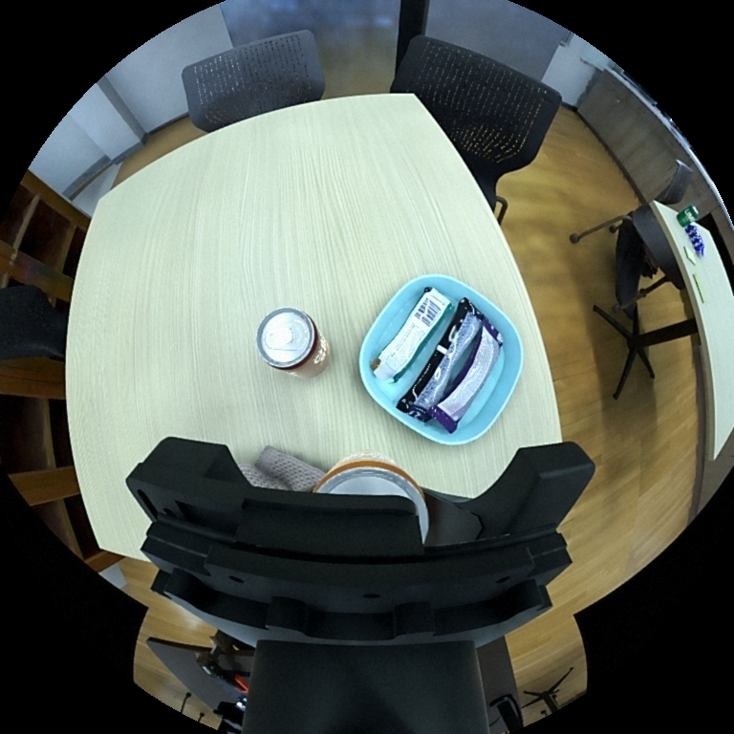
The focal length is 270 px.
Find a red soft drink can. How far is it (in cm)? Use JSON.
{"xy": [296, 334], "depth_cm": 22.9}
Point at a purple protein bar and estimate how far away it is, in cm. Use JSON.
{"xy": [470, 372], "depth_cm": 29.7}
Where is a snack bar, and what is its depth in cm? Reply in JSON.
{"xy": [437, 383], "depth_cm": 29.8}
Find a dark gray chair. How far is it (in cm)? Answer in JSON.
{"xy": [480, 172], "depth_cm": 66.5}
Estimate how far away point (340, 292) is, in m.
0.341
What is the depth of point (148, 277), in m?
0.349
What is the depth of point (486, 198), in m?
0.704
